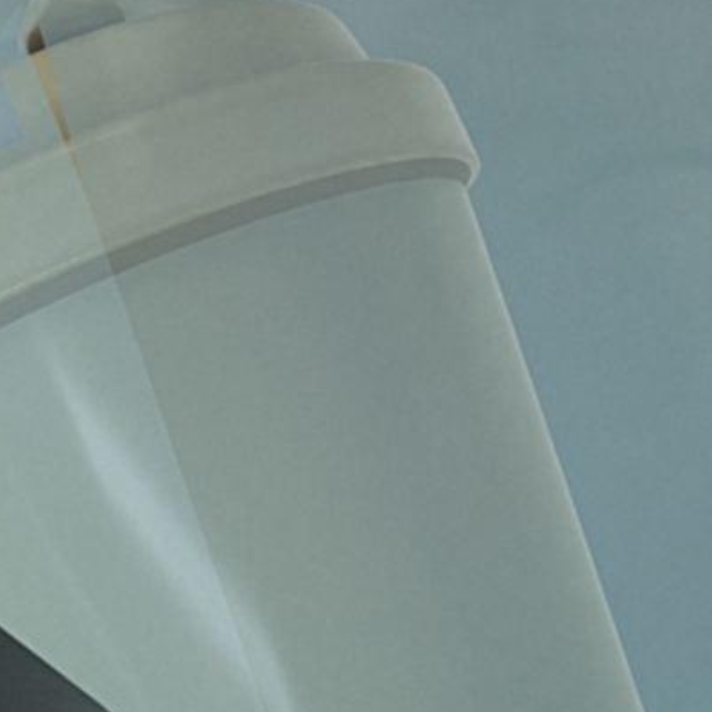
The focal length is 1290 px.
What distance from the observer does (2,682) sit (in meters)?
0.040

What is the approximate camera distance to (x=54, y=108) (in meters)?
0.137

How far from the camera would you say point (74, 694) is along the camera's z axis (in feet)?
0.158

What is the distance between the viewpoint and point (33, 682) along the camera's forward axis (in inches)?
1.70
